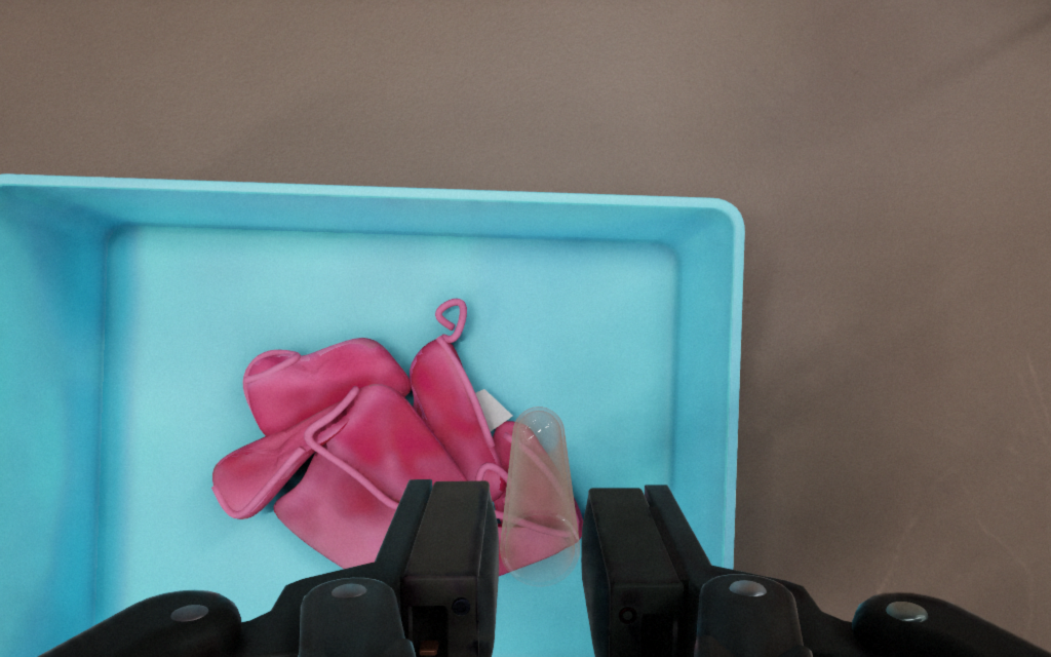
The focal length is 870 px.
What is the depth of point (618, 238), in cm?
44.6
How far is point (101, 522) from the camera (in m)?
0.45
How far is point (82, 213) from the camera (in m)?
0.42
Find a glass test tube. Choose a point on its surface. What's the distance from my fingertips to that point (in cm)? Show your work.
Where the fingertips would meet: pixel (539, 534), depth ≈ 17.1 cm
Glass test tube: pixel (542, 546), depth ≈ 18.2 cm
Forward = object depth − fingertip depth = 18.2 − 17.1 = 1.1 cm
Right of the fingertips ≈ 0.1 cm
Down from the fingertips ≈ 0.5 cm
Distance = √(forward² + right² + down²) = √(1.1² + 0.1² + 0.5²) = 1.2 cm
